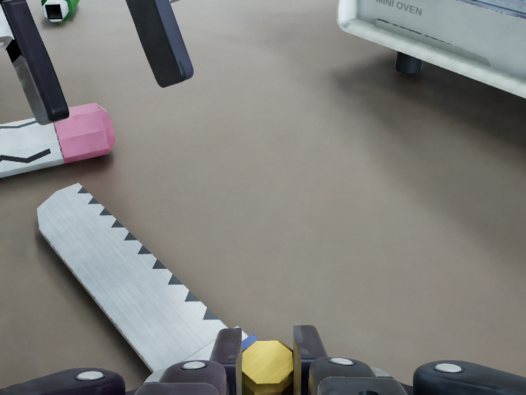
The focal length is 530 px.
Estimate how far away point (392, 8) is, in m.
0.374
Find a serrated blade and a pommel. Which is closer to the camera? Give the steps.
Serrated blade: at (165, 328), depth ~ 19.1 cm
Pommel: at (94, 138), depth ~ 29.4 cm
Compare the depths: 19.1 < 29.4
Answer: serrated blade
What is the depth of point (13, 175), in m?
0.296
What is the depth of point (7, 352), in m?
0.198
